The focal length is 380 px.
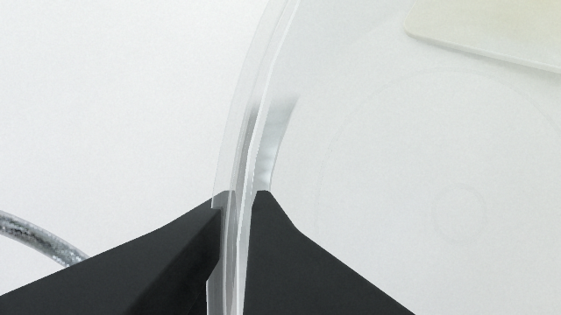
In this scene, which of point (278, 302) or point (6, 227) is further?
point (6, 227)

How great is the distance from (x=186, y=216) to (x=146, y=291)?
29 millimetres

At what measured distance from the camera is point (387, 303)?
3.5 cm

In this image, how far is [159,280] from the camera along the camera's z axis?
41 mm

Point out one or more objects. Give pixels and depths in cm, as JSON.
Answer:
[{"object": "grey metallic tap", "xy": [36, 241], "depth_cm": 29.9}]

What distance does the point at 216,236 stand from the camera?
0.07 metres

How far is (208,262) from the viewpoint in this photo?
0.06m

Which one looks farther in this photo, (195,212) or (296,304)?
(195,212)

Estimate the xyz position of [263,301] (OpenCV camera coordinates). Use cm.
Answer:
(-0.2, 1.3, 3.5)

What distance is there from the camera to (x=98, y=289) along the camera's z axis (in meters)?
0.04

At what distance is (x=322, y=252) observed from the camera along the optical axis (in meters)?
0.05

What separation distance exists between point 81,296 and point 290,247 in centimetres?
2.5

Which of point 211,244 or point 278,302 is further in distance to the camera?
point 211,244

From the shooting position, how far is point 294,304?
34 millimetres

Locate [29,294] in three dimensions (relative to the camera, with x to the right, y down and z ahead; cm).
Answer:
(-2.4, 1.3, 3.6)

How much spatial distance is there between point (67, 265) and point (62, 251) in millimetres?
12

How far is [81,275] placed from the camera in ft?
0.13
